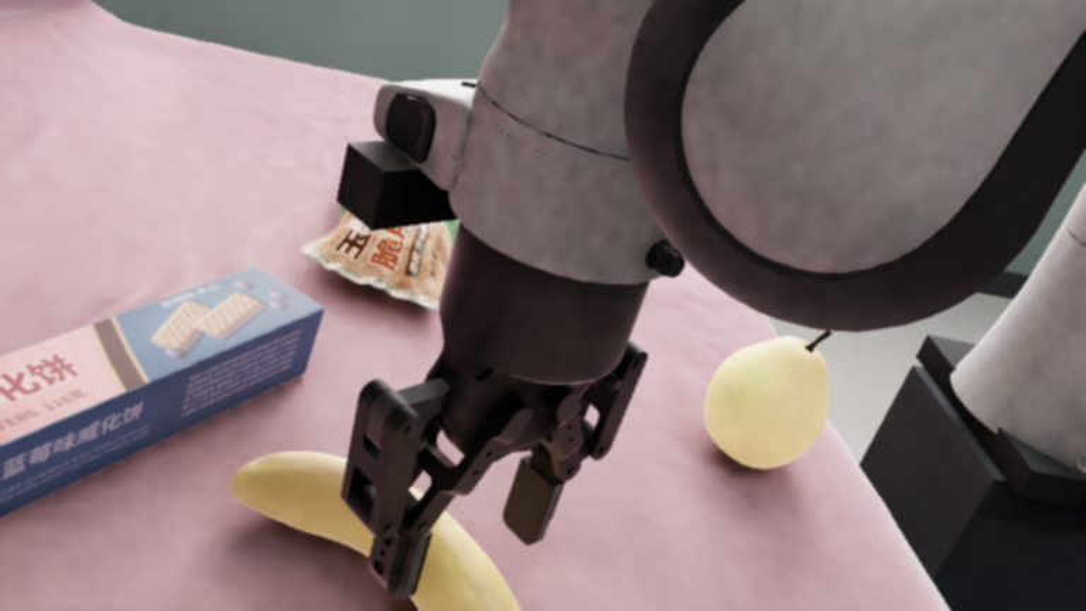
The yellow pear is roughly 7.1 cm across.
